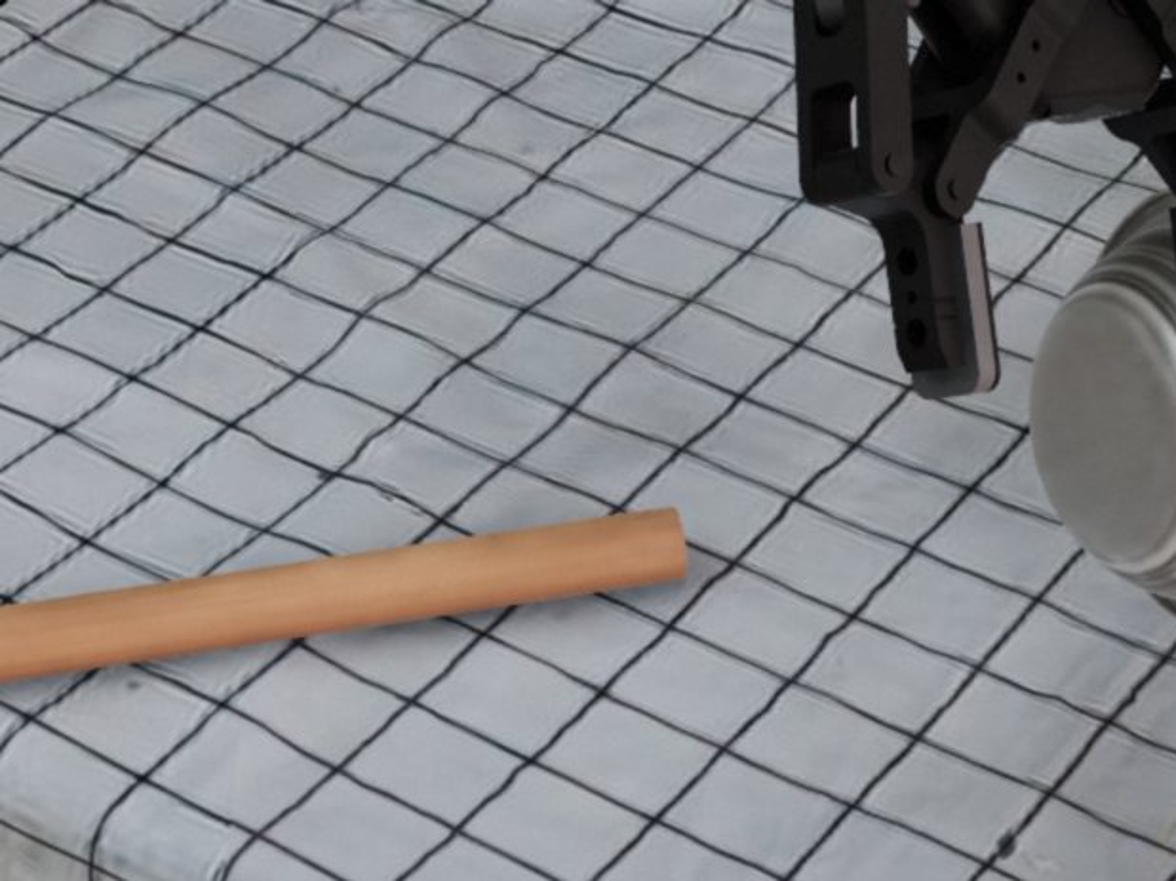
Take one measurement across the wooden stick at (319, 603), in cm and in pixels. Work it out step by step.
True span ≈ 2.4 cm
Opposite edges: (313, 559), (324, 633)
Span in pixels = √((324 − 313)² + (633 − 559)²) = 75 px
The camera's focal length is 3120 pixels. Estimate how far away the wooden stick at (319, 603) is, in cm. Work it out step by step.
Distance from the camera = focal length × true span / span in pixels = 3120 × 2.4 / 75 = 99.8 cm
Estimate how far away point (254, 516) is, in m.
1.070
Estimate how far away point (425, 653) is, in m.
1.016
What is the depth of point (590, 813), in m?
0.959
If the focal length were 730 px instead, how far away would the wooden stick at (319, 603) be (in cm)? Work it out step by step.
Distance from the camera = focal length × true span / span in pixels = 730 × 2.4 / 75 = 23.4 cm
